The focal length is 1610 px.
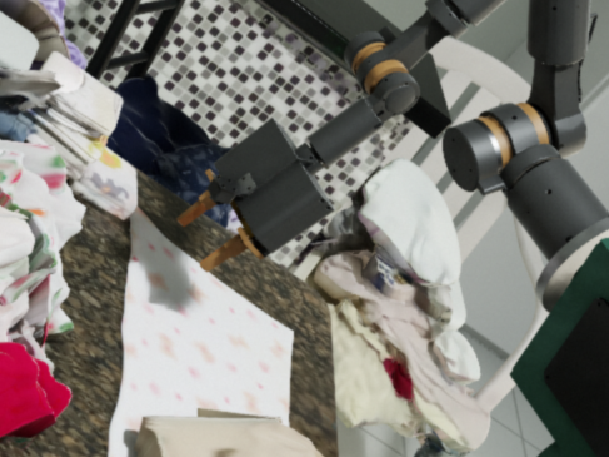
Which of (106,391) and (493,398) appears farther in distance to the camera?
(493,398)

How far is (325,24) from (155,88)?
35.6 cm

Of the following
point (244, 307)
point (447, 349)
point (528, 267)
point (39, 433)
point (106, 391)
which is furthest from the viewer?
point (528, 267)

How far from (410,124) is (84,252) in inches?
40.66

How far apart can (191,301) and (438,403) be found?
1157 mm

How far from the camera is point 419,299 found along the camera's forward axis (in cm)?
301.9

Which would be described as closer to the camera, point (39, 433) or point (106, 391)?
point (39, 433)

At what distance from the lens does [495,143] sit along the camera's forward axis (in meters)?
1.963

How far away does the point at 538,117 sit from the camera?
1.989 m

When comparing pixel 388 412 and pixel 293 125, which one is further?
pixel 388 412

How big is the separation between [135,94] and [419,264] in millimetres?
716

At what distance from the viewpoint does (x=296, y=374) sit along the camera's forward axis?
1.984 metres

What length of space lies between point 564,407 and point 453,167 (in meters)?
0.341

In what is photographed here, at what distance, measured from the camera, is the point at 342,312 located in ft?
9.684

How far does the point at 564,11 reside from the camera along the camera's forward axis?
189.4 cm

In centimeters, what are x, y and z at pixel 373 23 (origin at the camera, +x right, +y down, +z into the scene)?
(12.1, -36.2, 284.2)

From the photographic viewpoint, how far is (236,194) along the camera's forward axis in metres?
1.796

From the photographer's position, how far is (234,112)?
2.745m

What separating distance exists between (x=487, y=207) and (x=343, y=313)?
1.985 ft

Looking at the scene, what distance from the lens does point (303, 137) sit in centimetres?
277.2

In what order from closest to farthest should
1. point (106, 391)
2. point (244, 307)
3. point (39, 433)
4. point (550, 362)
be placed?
point (39, 433) < point (106, 391) < point (550, 362) < point (244, 307)

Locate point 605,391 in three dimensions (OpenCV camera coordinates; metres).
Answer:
(0.337, 0.182, 1.801)

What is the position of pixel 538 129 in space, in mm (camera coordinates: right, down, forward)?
(288, -122, 1983)
